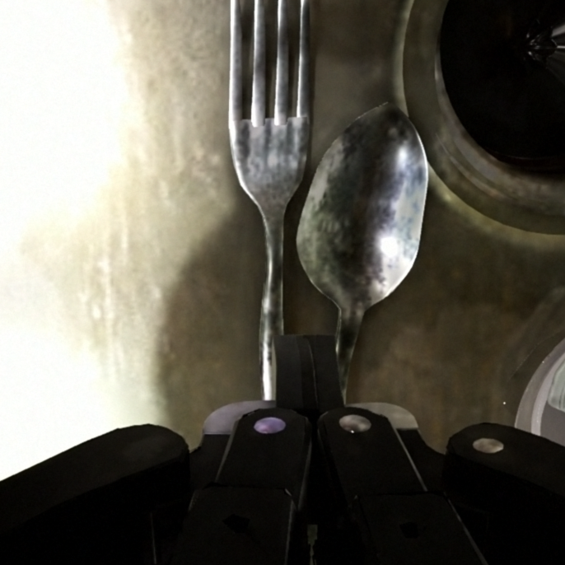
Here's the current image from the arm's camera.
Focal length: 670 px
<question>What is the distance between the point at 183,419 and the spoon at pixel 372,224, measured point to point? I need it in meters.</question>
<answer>0.089 meters</answer>
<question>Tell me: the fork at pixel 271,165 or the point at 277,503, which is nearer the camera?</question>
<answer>The point at 277,503 sits closer.</answer>
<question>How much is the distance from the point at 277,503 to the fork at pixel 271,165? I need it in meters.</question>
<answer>Roughly 0.135 meters.</answer>
